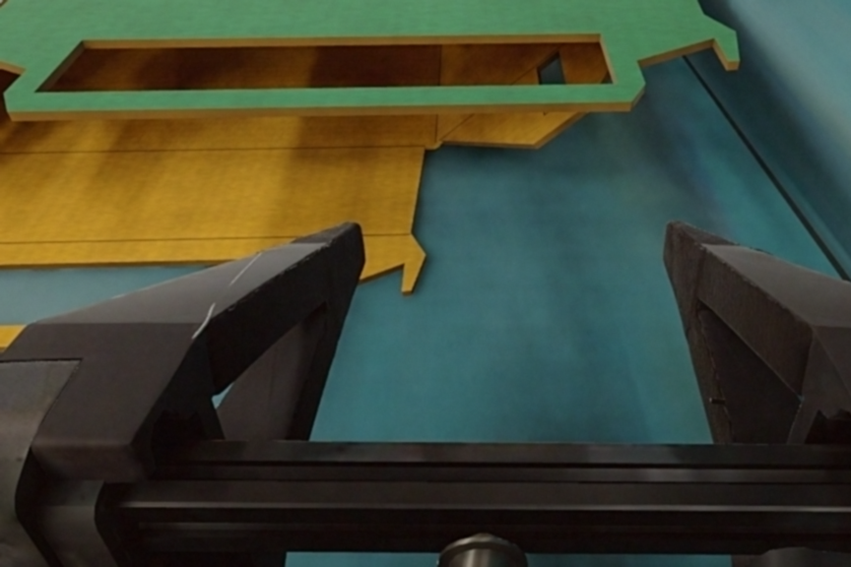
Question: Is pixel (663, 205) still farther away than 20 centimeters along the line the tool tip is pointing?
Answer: No.

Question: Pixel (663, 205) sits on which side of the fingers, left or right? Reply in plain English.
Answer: Compared with the jaws, pixel (663, 205) is off to the right.

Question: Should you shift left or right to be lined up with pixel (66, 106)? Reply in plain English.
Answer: Measured against the claw, pixel (66, 106) lies left.

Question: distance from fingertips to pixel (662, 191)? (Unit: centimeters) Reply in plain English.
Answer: The distance separating pixel (662, 191) from the fingertips is 13.8 centimeters.

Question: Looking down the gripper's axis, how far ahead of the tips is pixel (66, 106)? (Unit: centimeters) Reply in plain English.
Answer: Pixel (66, 106) lies ahead of the gripper tips, along the gripper axis, by 2.3 centimeters.

